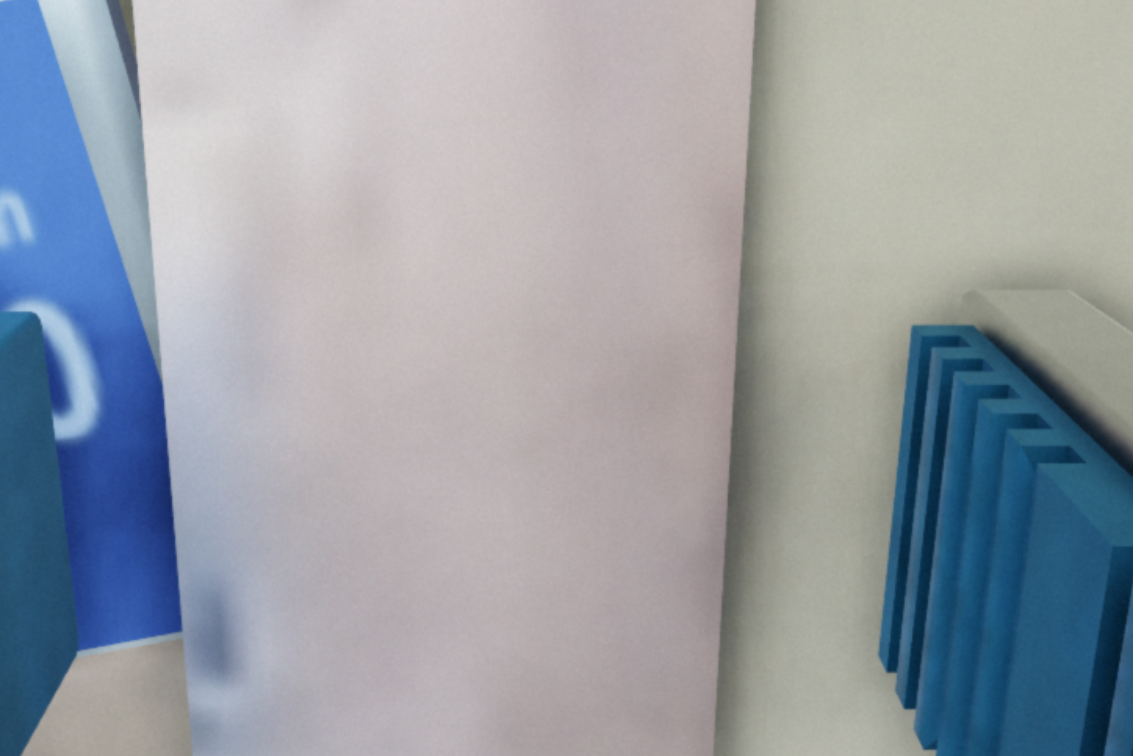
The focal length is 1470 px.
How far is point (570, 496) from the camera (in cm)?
8.5
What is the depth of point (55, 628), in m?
0.084
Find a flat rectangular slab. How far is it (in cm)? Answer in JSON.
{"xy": [362, 235], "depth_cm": 8.0}
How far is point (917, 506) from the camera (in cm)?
7.8
